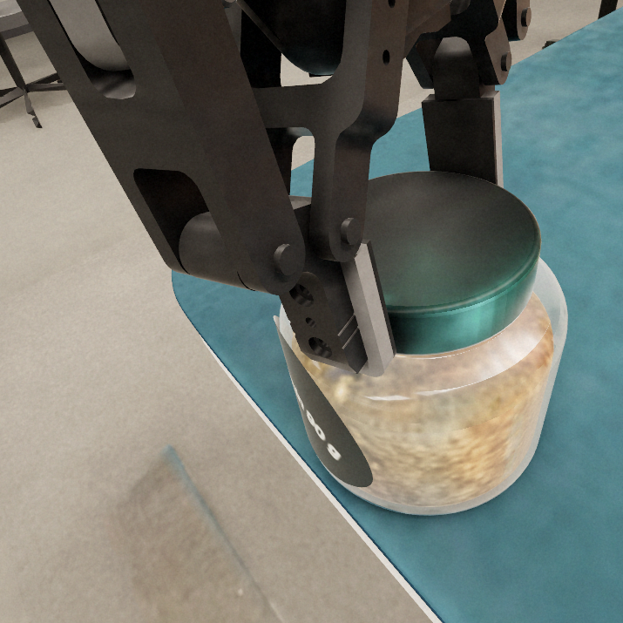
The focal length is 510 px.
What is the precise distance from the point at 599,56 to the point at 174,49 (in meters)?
0.493

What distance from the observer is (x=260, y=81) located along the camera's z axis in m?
0.104

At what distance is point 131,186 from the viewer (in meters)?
0.083

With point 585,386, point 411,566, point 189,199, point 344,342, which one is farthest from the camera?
point 585,386

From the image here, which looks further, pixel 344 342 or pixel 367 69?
pixel 344 342

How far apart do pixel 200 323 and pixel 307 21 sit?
19.5 cm

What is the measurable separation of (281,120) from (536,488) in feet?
0.503

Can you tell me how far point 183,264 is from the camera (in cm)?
9.1

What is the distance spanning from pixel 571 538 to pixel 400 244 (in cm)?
11.2

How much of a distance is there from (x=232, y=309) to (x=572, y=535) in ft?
0.591

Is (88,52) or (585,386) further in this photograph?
(585,386)

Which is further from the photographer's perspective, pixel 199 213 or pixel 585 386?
pixel 585 386

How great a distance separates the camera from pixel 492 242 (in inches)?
5.41

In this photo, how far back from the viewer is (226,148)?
0.070m

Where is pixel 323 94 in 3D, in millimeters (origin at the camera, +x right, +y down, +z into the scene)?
(2, -38, 89)

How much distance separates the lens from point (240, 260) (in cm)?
8.0

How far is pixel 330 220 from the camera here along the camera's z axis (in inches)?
3.63

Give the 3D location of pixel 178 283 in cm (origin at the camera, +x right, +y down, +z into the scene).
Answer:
(-7.6, -1.6, 29.5)

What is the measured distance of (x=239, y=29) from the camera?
0.322 feet

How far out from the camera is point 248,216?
0.076 metres

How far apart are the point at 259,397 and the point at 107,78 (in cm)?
17.0

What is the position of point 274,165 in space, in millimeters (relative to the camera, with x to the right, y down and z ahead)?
(-6, -22, 78)

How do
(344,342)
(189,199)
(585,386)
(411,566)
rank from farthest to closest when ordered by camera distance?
(585,386)
(411,566)
(344,342)
(189,199)
